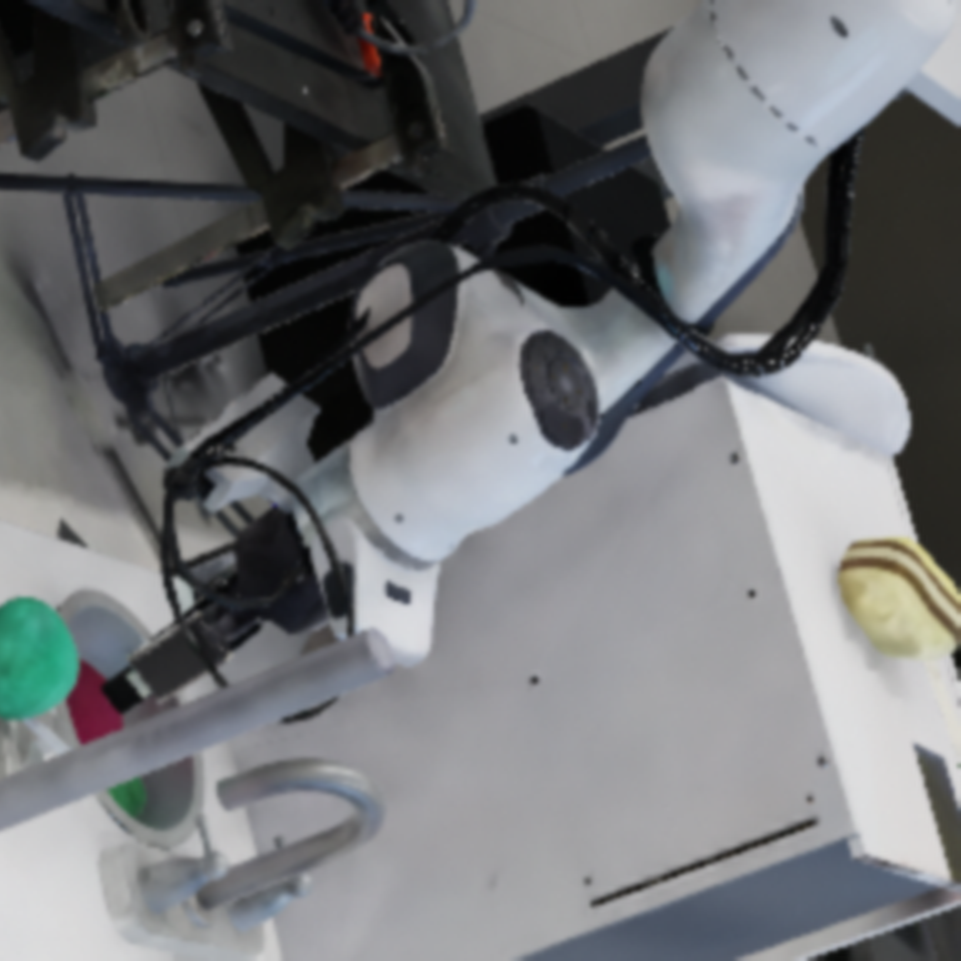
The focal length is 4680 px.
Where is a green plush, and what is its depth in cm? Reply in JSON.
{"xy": [38, 649], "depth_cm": 262.5}
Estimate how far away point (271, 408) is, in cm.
261.1
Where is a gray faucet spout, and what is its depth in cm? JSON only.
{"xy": [235, 882], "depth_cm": 275.9}
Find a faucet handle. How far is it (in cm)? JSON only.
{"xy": [165, 889], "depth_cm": 272.3}
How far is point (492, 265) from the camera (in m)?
2.635
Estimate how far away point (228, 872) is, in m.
2.764
